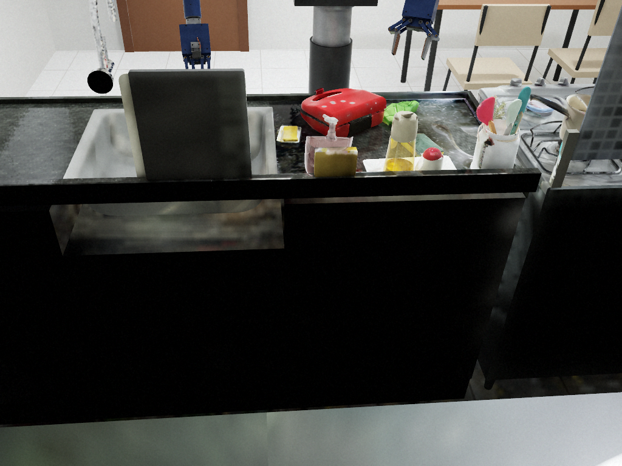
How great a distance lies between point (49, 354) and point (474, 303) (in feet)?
4.283

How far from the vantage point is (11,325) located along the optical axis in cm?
172.1

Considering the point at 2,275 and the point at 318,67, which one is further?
the point at 318,67

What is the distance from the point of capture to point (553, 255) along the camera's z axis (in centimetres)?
174.2

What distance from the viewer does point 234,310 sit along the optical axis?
176.0 centimetres

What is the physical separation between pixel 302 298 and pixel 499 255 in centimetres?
58.4

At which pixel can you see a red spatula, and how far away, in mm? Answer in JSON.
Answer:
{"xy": [488, 112], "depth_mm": 1534}

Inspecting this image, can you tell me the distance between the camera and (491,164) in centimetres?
157.8

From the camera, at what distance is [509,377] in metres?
2.083

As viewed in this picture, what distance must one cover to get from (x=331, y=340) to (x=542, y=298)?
669 millimetres

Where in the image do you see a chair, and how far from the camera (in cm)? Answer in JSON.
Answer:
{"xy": [516, 30], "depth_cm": 298.6}

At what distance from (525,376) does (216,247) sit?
3.954 feet

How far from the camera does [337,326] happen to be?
6.042 ft

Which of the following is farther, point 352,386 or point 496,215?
point 352,386

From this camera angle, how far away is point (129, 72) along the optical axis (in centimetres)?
129.1

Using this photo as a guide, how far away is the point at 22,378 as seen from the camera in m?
1.864

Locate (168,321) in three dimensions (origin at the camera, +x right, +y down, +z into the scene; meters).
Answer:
(-0.423, 0.264, 1.766)

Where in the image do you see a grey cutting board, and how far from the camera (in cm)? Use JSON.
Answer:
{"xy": [187, 145], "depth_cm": 141.5}

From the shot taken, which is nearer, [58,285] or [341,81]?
[58,285]

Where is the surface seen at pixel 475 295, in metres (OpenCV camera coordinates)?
(0.500, 0.189, 1.808)

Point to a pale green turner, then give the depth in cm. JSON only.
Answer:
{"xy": [511, 110], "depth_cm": 148.7}
